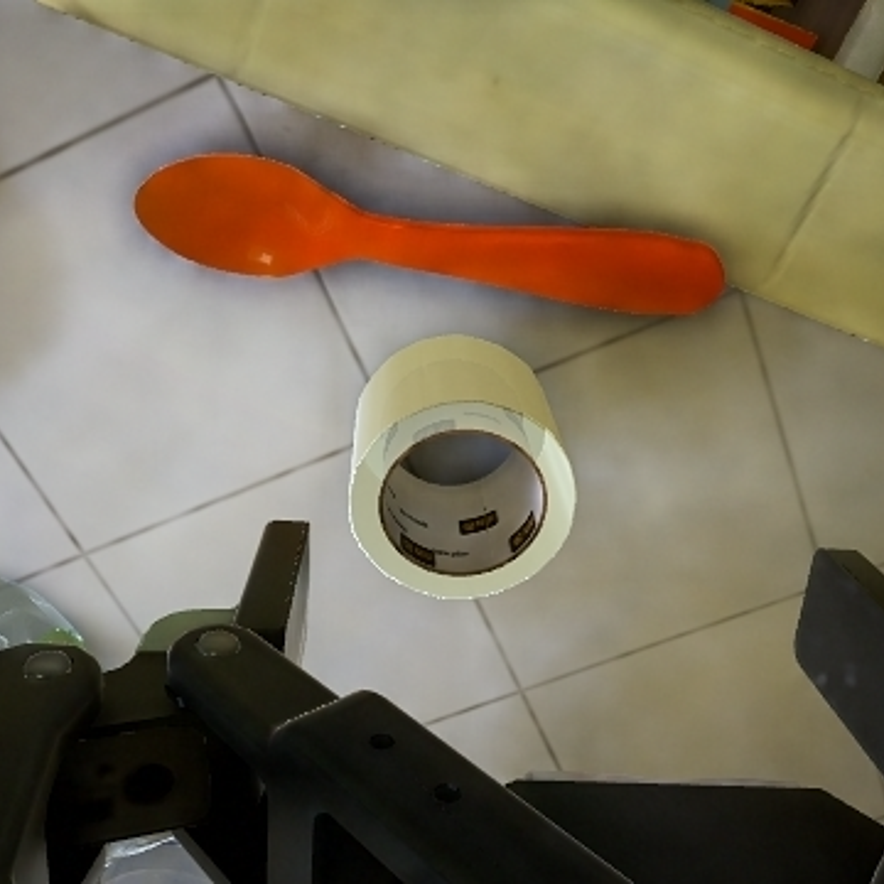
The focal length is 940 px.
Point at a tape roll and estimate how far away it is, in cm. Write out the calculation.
Location: (494, 516)
Opposite edges: (462, 337), (462, 598)
Size in the image = 598 - 337 = 261 px
Physical size ≈ 7.2 cm
Depth = focal length × physical size / size in the image = 940 × 7.2 / 261 = 25.9 cm
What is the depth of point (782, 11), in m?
0.410
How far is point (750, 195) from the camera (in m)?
0.249
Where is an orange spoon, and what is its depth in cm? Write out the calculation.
Location: (298, 229)
Opposite edges: (135, 196), (719, 293)
Size in the image = √((719 - 135)² + (293 - 196)²) = 592 px
Physical size ≈ 15.7 cm
Depth = focal length × physical size / size in the image = 940 × 15.7 / 592 = 24.9 cm
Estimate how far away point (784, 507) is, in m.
0.296
